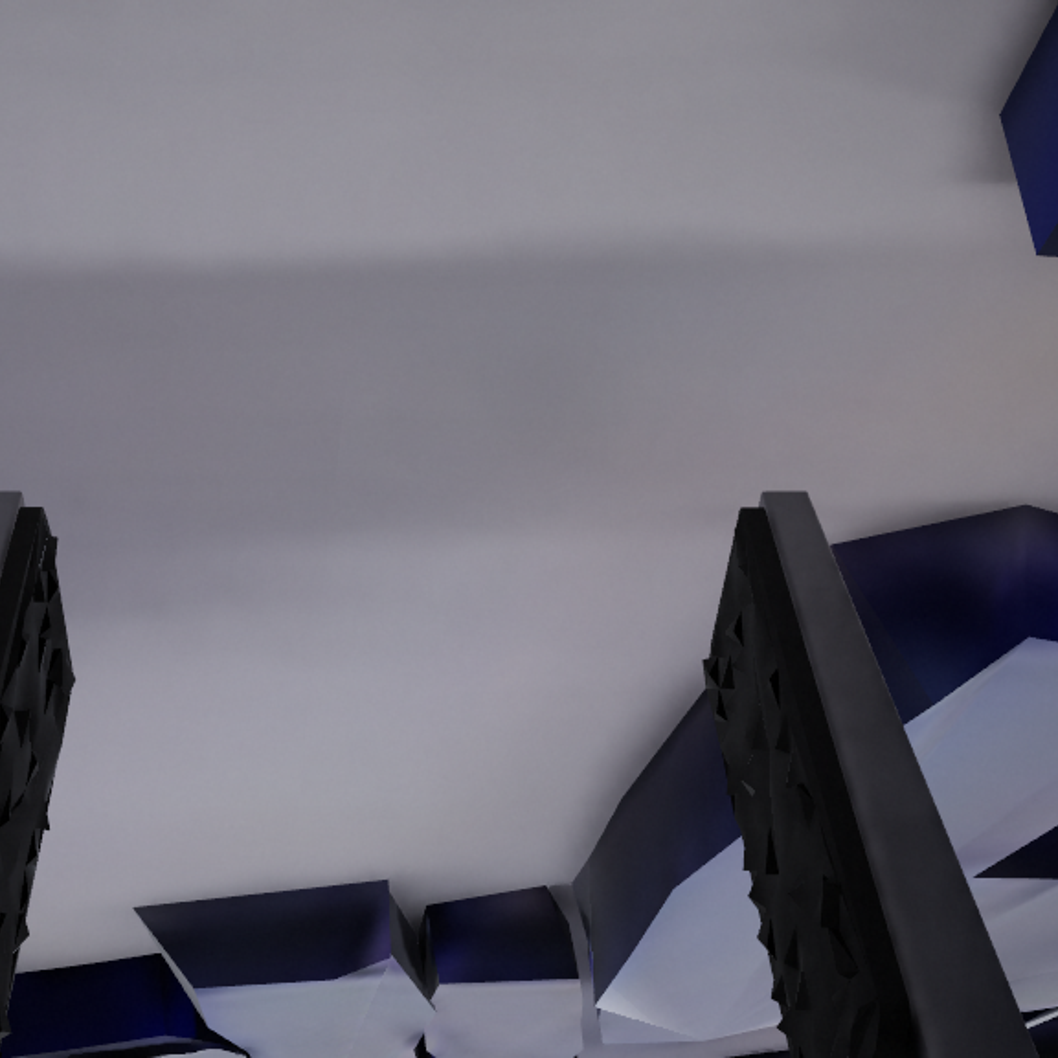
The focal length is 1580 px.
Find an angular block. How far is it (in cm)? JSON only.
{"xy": [285, 976], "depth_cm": 42.8}
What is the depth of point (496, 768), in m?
0.360
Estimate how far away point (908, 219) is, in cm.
19.7
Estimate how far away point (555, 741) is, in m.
0.347
